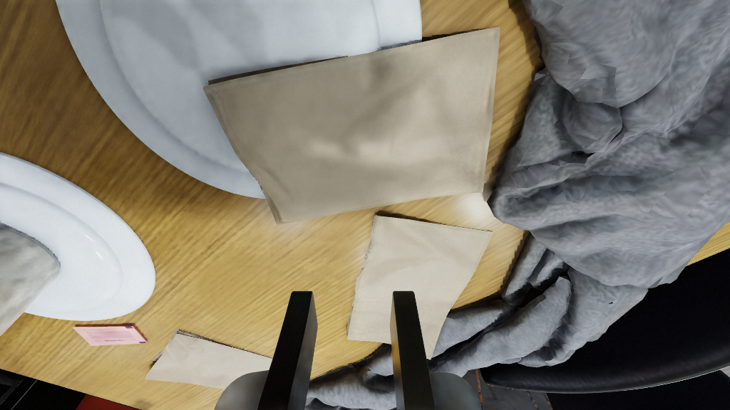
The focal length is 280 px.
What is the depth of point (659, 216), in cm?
15.6
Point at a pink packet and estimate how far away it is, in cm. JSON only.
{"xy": [127, 334], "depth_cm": 29.1}
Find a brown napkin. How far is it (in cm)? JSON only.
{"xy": [374, 132], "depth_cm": 17.2}
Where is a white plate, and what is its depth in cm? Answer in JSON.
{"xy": [60, 216], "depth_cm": 20.0}
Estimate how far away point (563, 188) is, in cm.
18.1
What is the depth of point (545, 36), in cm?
13.3
